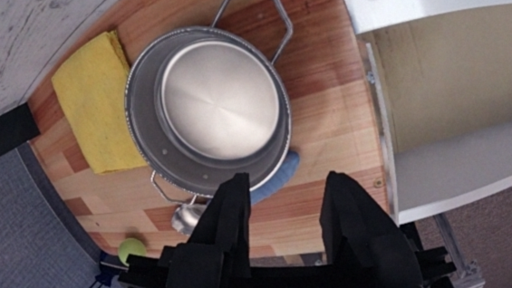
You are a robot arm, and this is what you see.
Q: How far forward of the tool tip is the silver metal pot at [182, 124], along the tool axis (centimeters)?
A: roughly 7.4cm
Q: Tell me how far the end effector's fingertips are from the point at [107, 39]. (Unit: centimeters)
A: roughly 15.1cm
Q: Please report the distance between the fingertips and the point at [323, 73]. (Unit: centimeters)
A: roughly 7.3cm
Q: Looking at the gripper, is the silver metal pot off to its left or its right?
A: left
Q: how far sideways is the point at [39, 99] from the tool tip
(Unit: centimeters)
A: left by 25.6cm
Q: In this picture, how far from the camera is the point at [39, 99] (centimeters)?
A: roughly 18.4cm
